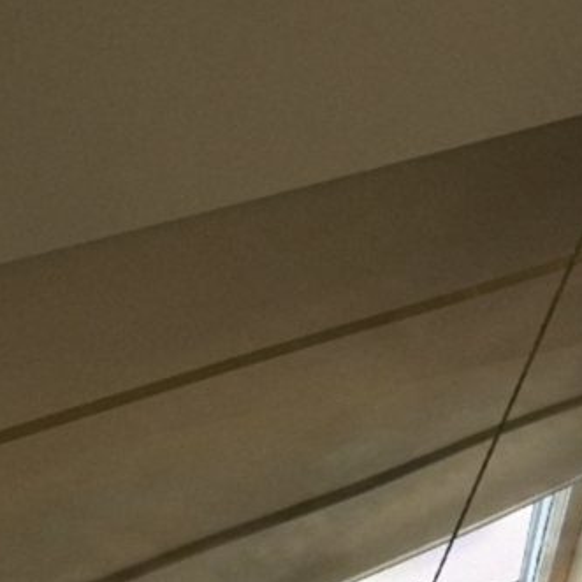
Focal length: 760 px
From the lens, the point at (240, 380) is about 0.549 meters away.
Along the camera's viewing axis, the point at (187, 544) is 0.679 meters out.
The depth of the point at (465, 199) is 0.479 meters.
The camera sees the point at (187, 361) at a depth of 0.518 meters.
The distance from the camera to the point at (570, 382) is 0.695 meters.
From the viewpoint of this photo, the point at (291, 317) is 0.515 meters away.
Along the camera's viewing axis, the point at (41, 496) is 0.578 meters out.
